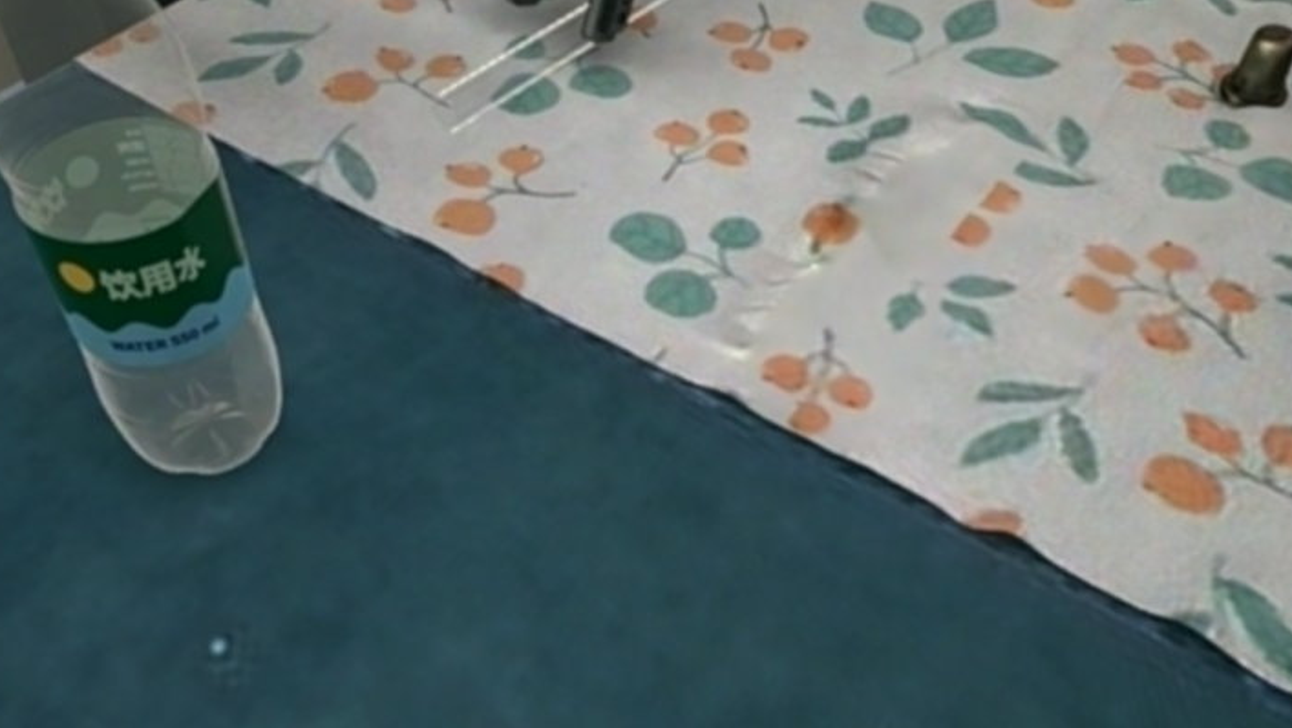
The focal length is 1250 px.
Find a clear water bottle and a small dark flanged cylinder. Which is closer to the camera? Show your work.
Clear water bottle: pixel (105, 191), depth ≈ 36.6 cm
Small dark flanged cylinder: pixel (1272, 55), depth ≈ 59.7 cm
Comparison: 36.6 < 59.7
Closer to the camera: clear water bottle
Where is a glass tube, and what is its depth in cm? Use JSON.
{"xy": [446, 110], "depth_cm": 61.6}
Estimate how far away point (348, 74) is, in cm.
64.7
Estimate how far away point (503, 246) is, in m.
0.562
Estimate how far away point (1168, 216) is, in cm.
56.4
